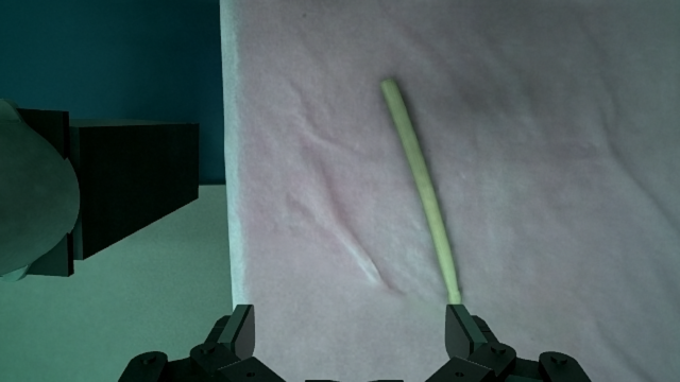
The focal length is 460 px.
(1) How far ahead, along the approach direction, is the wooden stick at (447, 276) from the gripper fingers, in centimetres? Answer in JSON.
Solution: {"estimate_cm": 24.5}
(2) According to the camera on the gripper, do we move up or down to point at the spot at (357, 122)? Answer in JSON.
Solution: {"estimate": "up"}
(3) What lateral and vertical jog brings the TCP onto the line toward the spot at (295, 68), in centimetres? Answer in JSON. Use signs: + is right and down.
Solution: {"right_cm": -4.8, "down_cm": -13.6}
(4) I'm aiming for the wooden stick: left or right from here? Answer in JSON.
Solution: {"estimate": "right"}
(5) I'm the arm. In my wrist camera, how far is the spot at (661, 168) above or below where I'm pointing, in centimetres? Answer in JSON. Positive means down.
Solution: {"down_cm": -3.8}
